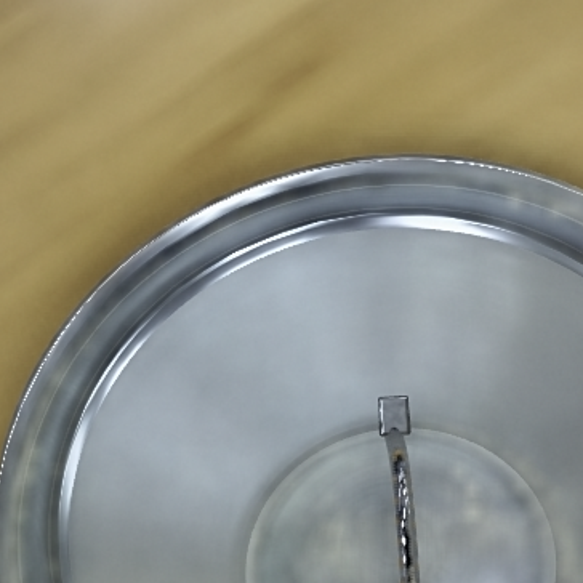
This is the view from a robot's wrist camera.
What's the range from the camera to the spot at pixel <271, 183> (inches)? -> Roughly 5.2 inches.
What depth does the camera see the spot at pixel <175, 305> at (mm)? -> I'd say 141 millimetres.
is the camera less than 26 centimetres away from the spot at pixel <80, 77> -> Yes.
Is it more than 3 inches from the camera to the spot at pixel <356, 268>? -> Yes.
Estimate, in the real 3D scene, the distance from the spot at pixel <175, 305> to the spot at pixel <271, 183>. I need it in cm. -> I'd say 2.3 centimetres.
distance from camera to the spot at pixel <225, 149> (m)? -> Depth: 0.137 metres.
